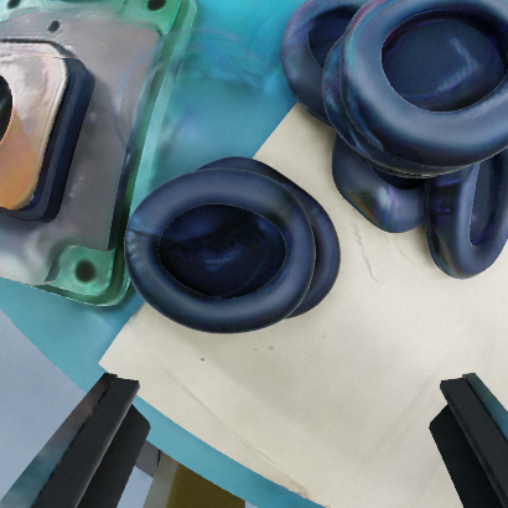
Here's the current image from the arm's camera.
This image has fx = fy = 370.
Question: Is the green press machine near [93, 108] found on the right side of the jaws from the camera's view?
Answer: No.

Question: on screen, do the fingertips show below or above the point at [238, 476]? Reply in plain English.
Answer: The fingertips appear above the point at [238, 476] in the picture.

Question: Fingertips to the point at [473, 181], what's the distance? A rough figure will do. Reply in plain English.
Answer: Right now, the point at [473, 181] is 13 centimetres from the gripper tips.

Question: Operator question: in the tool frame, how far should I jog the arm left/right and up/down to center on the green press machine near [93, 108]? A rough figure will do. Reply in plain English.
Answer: The in-plane displacement from the gripper axis to the green press machine near [93, 108] amounts to 10 centimetres left and 10 centimetres up.

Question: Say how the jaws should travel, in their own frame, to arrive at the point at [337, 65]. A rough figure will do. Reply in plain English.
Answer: Along the gripper's own axes, the point at [337, 65] is offset from the fingertips by 2 centimetres right, 11 centimetres up and 5 centimetres forward.

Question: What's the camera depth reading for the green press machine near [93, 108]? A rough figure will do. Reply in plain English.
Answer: The distance from the camera to the green press machine near [93, 108] comes out to 17 centimetres.

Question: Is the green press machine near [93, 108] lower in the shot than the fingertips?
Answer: No.

